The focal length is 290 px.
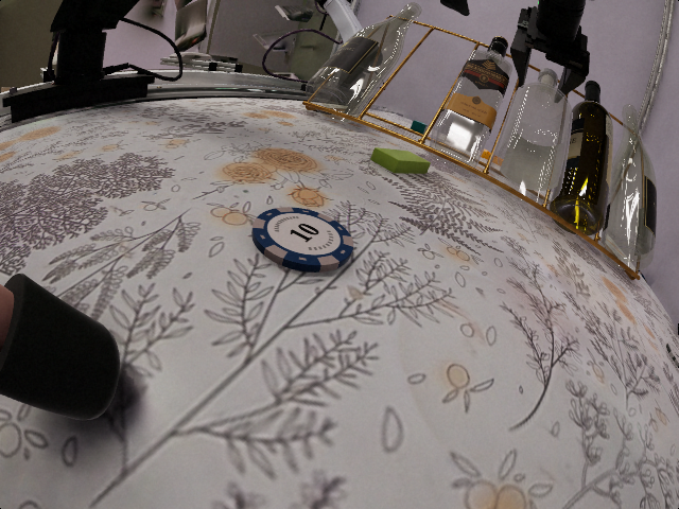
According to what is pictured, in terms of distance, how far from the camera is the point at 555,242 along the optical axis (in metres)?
0.23

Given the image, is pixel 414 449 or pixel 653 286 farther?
pixel 653 286

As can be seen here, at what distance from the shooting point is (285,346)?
0.07 meters

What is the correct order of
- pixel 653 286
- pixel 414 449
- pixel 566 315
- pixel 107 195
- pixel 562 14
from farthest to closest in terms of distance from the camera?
pixel 653 286 > pixel 562 14 > pixel 566 315 > pixel 107 195 > pixel 414 449

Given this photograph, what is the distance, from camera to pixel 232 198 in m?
0.12

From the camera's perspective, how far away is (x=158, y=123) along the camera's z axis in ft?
0.63

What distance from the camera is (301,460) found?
0.05m

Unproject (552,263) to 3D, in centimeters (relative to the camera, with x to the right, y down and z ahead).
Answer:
(16.0, 0.7, 17.9)

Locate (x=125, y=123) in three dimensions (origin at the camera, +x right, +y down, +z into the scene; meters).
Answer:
(-0.178, -0.109, 0.180)

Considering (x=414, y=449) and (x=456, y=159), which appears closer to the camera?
(x=414, y=449)

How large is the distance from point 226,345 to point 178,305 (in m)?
0.02

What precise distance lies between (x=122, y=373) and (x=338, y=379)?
2.03 inches

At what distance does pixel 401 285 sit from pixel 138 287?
0.09 m

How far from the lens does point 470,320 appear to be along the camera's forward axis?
99mm

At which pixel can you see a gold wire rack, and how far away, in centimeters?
(446, 156), 31.2 centimeters

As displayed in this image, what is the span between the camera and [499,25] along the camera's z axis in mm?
617

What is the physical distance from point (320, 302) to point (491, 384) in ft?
0.20

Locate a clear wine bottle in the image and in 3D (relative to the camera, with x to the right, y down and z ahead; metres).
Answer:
[336,89], at (-0.003, -0.196, 0.309)

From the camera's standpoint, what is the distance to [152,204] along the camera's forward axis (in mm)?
102

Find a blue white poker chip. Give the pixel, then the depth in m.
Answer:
(317, 238), 0.108 m
